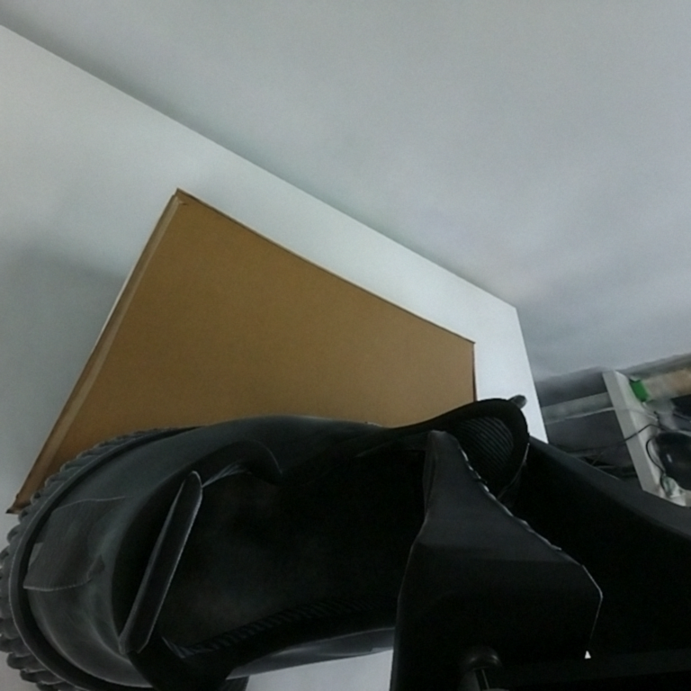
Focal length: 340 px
1. How far does the camera sit from the spot at pixel 161,423?
189 millimetres
2. Could you tell me how far apart the spot at pixel 142,667 and the spot at pixel 469,282 really are?
716 millimetres
3. quick q: the spot at pixel 647,549 under 30 millimetres from the cam?
no
4. Check: the spot at pixel 72,579 nearer than 30 millimetres to camera?
no
5. Looking at this photo, what's the depth of the spot at pixel 142,667?
42 millimetres
